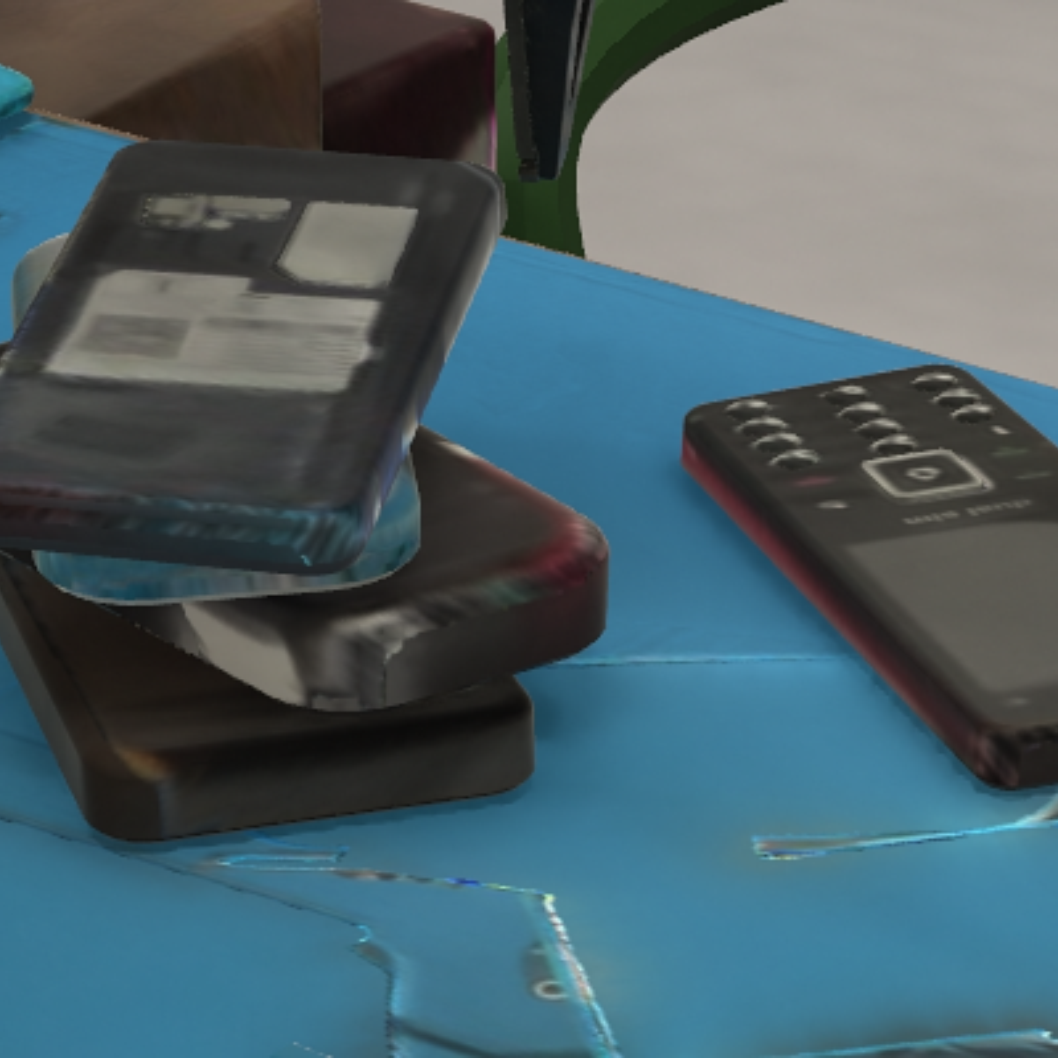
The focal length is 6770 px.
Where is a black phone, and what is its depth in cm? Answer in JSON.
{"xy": [170, 776], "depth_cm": 94.7}
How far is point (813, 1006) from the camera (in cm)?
91.6
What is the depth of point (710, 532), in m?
1.054
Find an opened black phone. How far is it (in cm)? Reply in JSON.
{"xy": [313, 279], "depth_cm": 100.5}
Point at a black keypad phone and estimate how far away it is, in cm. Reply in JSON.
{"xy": [932, 543], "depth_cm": 102.7}
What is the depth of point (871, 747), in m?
0.988
